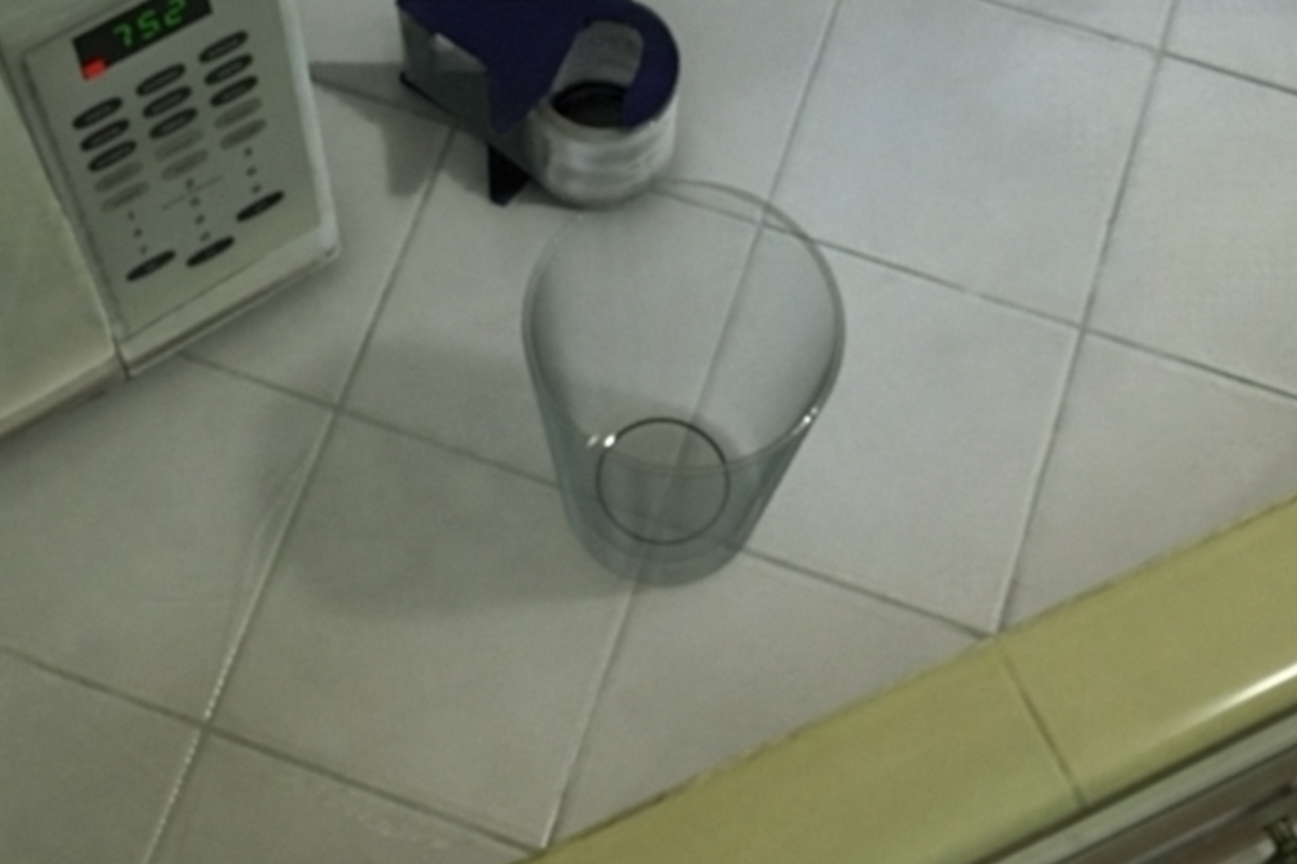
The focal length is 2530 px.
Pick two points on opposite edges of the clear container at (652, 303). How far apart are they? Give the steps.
True size ~ 8.4 cm
Edges: (540, 414), (845, 336)
Apparent size = sqrt((845 - 540)**2 + (414 - 336)**2) = 315 px
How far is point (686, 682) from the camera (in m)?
0.770
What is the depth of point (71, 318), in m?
0.694
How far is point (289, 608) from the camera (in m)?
0.783
